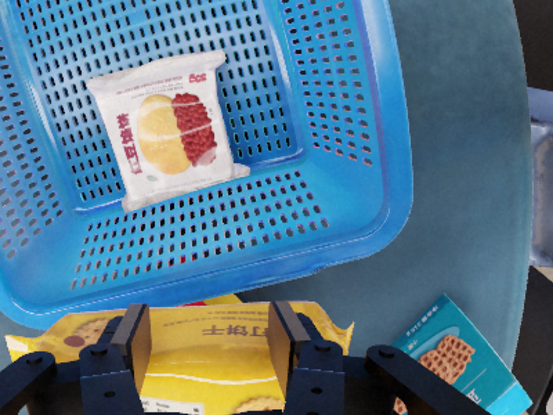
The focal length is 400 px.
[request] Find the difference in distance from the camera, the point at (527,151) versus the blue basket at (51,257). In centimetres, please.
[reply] 10.4 cm.
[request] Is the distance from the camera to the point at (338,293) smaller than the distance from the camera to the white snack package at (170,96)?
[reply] Nope.
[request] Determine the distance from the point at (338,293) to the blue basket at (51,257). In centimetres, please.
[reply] 25.0 cm.
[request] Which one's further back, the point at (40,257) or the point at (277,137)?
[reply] The point at (277,137).
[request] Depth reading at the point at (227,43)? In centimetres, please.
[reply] 26.9 cm.
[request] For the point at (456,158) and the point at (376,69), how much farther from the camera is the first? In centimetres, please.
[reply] 14.1 cm.
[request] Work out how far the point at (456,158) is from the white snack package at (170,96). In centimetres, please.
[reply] 24.8 cm.
